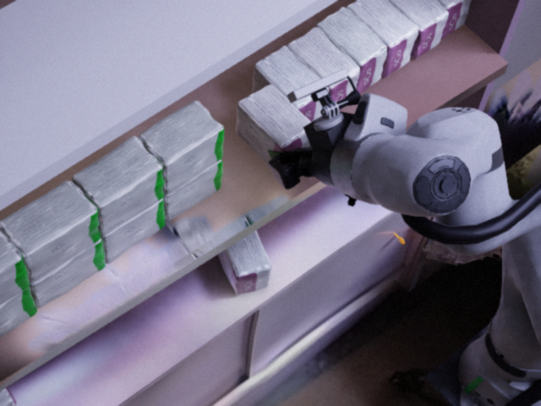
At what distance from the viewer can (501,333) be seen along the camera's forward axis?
161.3cm

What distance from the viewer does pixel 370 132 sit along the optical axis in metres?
1.358

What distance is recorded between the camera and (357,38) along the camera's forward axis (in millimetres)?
1605

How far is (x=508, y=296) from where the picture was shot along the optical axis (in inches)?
62.17

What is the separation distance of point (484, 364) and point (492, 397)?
60 mm

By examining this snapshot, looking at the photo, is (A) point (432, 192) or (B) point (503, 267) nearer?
(A) point (432, 192)

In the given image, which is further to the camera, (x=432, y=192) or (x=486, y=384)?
(x=486, y=384)

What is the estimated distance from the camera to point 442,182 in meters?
1.246

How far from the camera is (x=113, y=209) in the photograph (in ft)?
4.503

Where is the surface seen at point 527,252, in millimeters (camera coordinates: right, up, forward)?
(346, -67, 1497)

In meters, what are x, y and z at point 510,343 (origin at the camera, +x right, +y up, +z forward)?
(0.346, -0.203, 1.603)

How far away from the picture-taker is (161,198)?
1.441 metres

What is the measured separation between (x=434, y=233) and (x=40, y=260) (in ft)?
1.556

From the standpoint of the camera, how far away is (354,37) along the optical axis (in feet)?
5.267

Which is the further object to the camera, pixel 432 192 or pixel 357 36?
pixel 357 36

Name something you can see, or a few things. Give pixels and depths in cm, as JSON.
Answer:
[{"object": "white pack", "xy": [185, 152], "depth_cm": 140.2}]

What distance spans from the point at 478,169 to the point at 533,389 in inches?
20.09

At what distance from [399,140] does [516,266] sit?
12.90 inches
